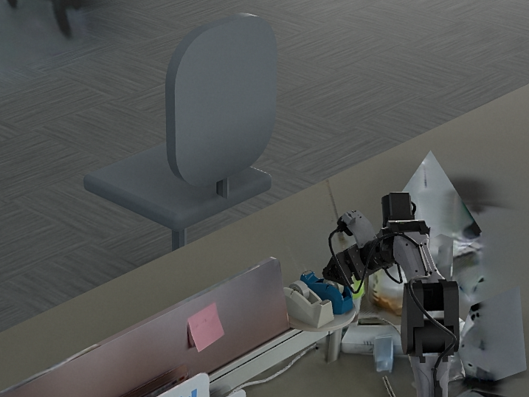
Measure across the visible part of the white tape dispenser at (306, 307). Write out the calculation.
Physical size ≈ 6.5 cm
Edge pixels: (301, 320), (314, 292)
Size in the image = sqrt((314 - 301)^2 + (320 - 292)^2) = 31 px
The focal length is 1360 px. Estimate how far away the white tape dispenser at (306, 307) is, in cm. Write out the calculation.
Depth = focal length * physical size / size in the image = 1360 * 6.5 / 31 = 285.2 cm
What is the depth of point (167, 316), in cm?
250.7
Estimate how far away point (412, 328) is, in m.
2.34
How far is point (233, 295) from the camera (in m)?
2.62
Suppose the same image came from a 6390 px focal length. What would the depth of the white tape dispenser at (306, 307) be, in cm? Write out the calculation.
Depth = focal length * physical size / size in the image = 6390 * 6.5 / 31 = 1339.8 cm
